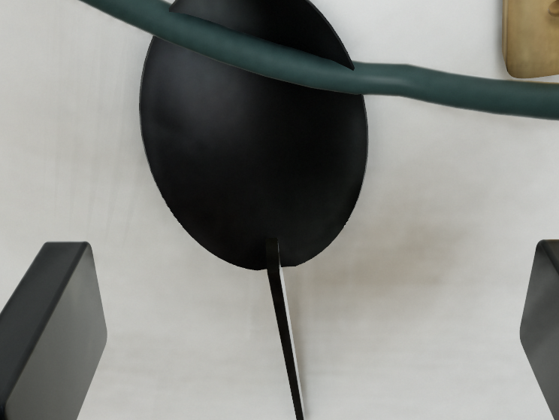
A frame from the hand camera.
The Euclidean distance from pixel x=8, y=406 to the black spoon at x=254, y=155 measures 13.7 cm.
Judging by eye, the black spoon at x=254, y=155 is 20.9 cm from the camera.
From where the picture was taken, pixel x=282, y=11 is about 17.1 cm away.
The z-distance from the camera to pixel x=316, y=62 is 17.9 cm.
Pixel x=8, y=406 lies at roughly 8.0 cm from the camera.
Comparing how far pixel x=32, y=380 and pixel x=293, y=163 are from the camera, the nearer is pixel x=32, y=380.
Looking at pixel x=249, y=220 and pixel x=29, y=342, the camera sits closer to pixel x=29, y=342.
distance from pixel x=249, y=220 to pixel x=293, y=163 is roughly 2.5 cm
